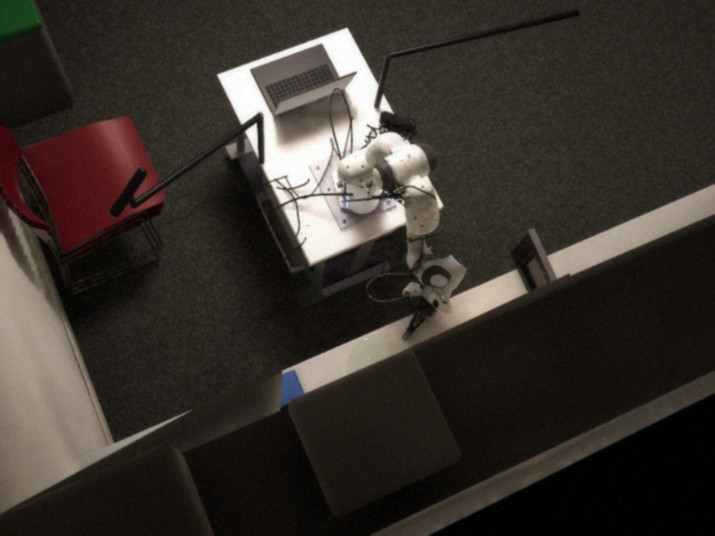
Compute the depth of the laptop @ 272,79 in camera coordinates.
(A) 21.0 feet
(B) 6.0 feet
(C) 11.2 feet
(D) 3.2 feet
C
Compute the depth of the dark panel @ 529,296 in camera coordinates.
(A) 2.5 feet
(B) 5.4 feet
B
Compute the depth of the spot at pixel 223,377 in camera coordinates.
(A) 17.7 feet
(B) 12.5 feet
(C) 8.8 feet
B
Compute the depth of the spot at pixel 394,142 in camera coordinates.
(A) 14.0 feet
(B) 22.5 feet
(C) 35.9 feet
(D) 8.8 feet
D
Compute the depth of the spot at pixel 329,86 in camera coordinates.
(A) 10.6 feet
(B) 5.7 feet
A
Compute the depth of the spot at pixel 17,355 in camera coordinates.
(A) 4.8 feet
(B) 2.8 feet
(C) 8.3 feet
(D) 1.6 feet
C
Is the spot at pixel 2,243 less than 4 feet out from the lens?
(A) Yes
(B) No
B
The spot at pixel 666,279 — depth?
(A) 11.1 feet
(B) 45.1 feet
(C) 5.5 feet
(D) 22.4 feet
C
